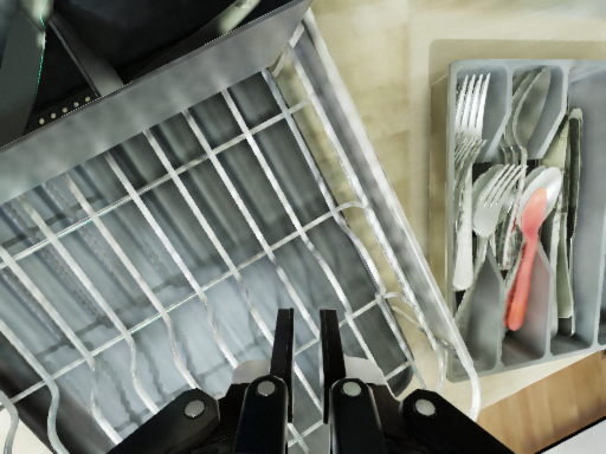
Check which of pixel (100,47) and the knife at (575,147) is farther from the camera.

I think the knife at (575,147).

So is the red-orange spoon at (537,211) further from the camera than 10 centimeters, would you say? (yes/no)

Yes.

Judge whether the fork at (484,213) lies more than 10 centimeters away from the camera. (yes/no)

Yes.

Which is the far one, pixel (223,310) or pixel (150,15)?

Pixel (223,310) lies farther out.

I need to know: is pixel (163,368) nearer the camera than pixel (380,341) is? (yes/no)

Yes.

